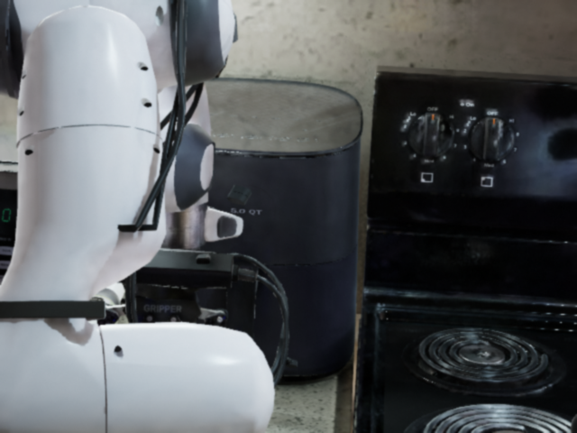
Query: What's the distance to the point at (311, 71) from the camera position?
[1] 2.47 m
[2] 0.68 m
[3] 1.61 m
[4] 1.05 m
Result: 1
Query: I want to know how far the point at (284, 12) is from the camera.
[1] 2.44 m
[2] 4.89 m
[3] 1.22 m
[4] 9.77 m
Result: 1
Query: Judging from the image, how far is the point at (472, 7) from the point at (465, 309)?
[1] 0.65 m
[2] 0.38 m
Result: 2
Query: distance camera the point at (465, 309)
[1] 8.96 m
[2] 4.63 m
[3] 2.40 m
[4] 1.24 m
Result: 3
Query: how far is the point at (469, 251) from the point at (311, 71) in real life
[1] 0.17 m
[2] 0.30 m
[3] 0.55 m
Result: 2
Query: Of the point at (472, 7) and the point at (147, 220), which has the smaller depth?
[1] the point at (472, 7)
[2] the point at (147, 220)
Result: 2
